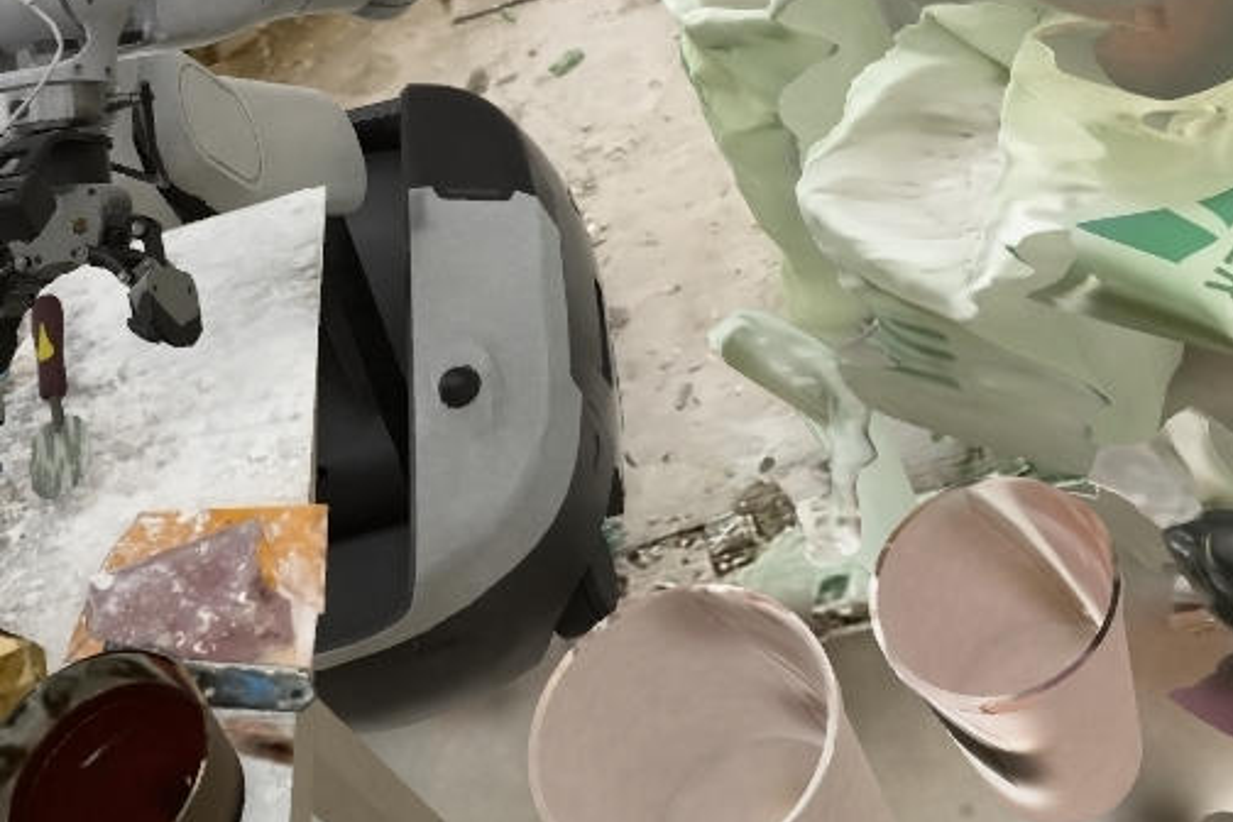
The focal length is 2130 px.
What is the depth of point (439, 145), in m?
2.44
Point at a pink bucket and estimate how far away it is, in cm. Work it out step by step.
Location: (999, 612)
Edge pixels: (939, 719), (1122, 571)
Apparent size = √((1122 - 939)² + (719 - 571)²) = 235 px
True size ≈ 21.9 cm
Distance from the camera = focal length × true size / apparent size = 2130 × 21.9 / 235 = 198.5 cm
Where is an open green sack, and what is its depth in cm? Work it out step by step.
Location: (908, 152)
Edge pixels: (951, 439), (1048, 9)
Apparent size = √((1048 - 951)² + (439 - 9)²) = 441 px
True size ≈ 42.7 cm
Distance from the camera = focal length × true size / apparent size = 2130 × 42.7 / 441 = 206.2 cm
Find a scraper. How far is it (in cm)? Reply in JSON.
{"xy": [50, 468], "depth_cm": 166.1}
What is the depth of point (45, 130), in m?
1.32
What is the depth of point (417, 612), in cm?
216.9
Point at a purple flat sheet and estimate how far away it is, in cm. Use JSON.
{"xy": [201, 620], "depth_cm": 153.4}
